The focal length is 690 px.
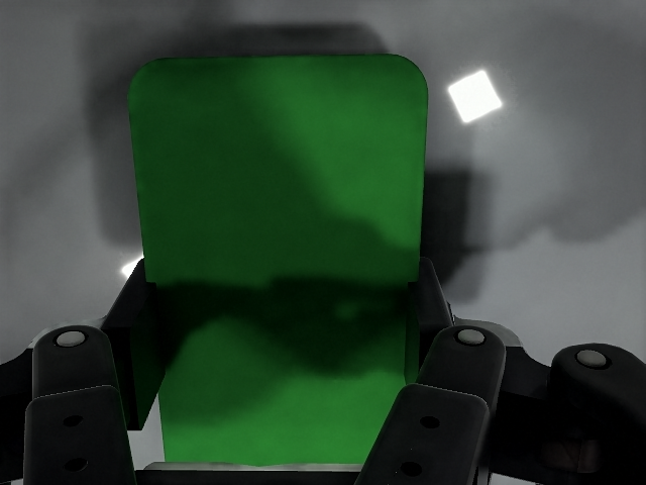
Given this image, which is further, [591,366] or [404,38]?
[404,38]

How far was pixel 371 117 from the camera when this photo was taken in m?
0.128

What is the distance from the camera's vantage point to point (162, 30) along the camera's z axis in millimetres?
148

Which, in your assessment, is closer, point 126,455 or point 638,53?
point 126,455

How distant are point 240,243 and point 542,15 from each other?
8.1 centimetres

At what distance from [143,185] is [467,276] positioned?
81mm

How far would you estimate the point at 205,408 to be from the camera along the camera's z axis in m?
0.152

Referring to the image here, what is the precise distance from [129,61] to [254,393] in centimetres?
7.8

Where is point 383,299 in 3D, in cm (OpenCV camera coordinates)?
(1.2, 1.2, 14.2)

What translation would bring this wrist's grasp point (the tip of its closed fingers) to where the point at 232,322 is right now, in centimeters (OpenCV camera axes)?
(-1.0, 0.6, -1.8)

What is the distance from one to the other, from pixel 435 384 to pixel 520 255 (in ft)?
0.248

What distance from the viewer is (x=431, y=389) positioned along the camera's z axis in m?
0.092

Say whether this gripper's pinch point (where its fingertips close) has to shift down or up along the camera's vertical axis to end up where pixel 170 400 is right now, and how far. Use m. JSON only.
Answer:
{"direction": "down", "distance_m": 0.024}

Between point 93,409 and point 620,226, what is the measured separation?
0.421 ft

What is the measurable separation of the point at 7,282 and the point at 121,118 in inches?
2.02

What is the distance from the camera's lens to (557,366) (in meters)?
0.107

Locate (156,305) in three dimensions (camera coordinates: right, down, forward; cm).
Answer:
(-3.4, 1.3, 14.1)

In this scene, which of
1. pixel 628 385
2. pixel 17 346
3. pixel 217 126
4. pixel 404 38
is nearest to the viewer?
pixel 628 385

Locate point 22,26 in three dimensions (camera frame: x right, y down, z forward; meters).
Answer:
(-0.065, -0.046, 0.148)

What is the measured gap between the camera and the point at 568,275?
0.552ft

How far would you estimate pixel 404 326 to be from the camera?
0.144m

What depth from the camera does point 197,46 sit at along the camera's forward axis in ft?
0.491

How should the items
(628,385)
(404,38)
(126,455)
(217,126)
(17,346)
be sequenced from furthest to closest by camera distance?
(17,346) → (404,38) → (217,126) → (628,385) → (126,455)

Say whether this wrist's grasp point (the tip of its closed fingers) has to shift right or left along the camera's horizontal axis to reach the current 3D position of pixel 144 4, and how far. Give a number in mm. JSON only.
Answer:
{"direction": "left", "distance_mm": 29}

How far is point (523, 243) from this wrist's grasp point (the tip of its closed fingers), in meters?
0.058

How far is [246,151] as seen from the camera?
0.131 meters
